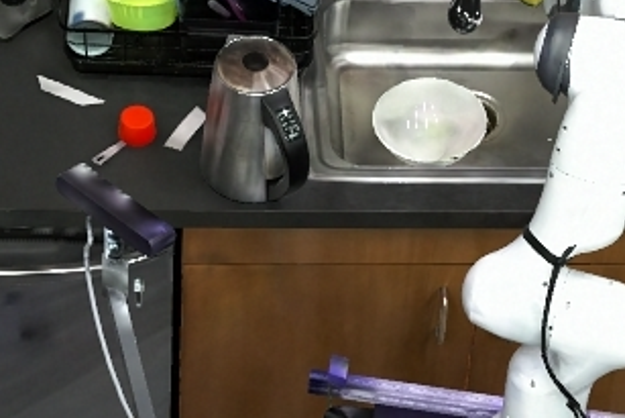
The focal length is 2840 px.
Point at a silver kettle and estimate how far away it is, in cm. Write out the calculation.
Pixel: (249, 129)
Opposite edges: (254, 37), (254, 203)
Span in pixels = 203 − 37 = 166 px
True span ≈ 25.2 cm
Distance = focal length × true span ÷ span in pixels = 2840 × 25.2 ÷ 166 = 431.1 cm
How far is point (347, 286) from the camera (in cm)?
434.5
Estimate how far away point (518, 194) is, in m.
4.226
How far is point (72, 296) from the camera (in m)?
4.303
